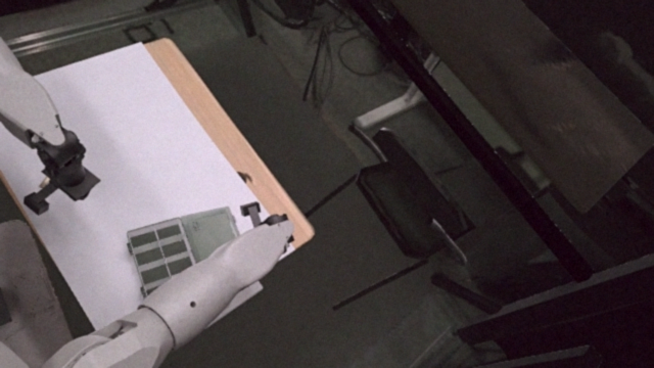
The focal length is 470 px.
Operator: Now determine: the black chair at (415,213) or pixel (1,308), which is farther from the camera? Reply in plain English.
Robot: That's the black chair at (415,213).
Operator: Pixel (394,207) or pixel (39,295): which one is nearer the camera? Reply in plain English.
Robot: It looks like pixel (39,295) is nearer.
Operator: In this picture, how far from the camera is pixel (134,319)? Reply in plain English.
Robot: Roughly 0.73 meters.
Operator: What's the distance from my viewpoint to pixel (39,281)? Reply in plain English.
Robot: Estimated at 1.44 meters.
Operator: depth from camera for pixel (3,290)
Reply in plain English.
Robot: Depth: 1.40 meters.
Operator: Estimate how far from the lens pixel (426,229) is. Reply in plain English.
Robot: I'd say 1.72 meters.
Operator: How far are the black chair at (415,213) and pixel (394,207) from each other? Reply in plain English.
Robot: About 0.08 meters.
